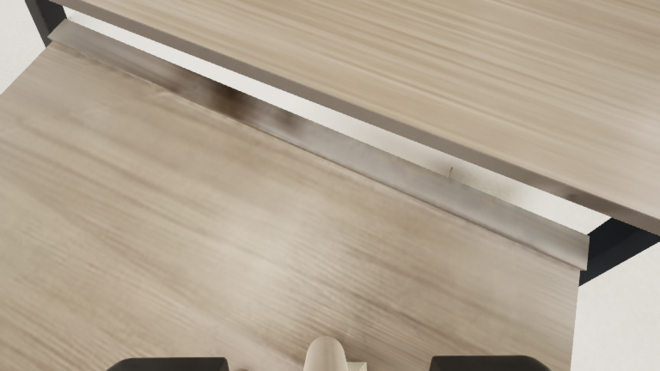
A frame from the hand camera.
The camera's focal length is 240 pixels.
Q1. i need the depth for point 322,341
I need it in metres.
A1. 0.176 m.

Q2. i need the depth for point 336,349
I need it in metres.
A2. 0.165 m.

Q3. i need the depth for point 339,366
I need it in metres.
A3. 0.137 m.

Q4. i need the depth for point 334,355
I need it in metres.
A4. 0.150 m.

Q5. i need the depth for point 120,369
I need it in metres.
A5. 0.040 m.

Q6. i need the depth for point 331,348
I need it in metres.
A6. 0.162 m.

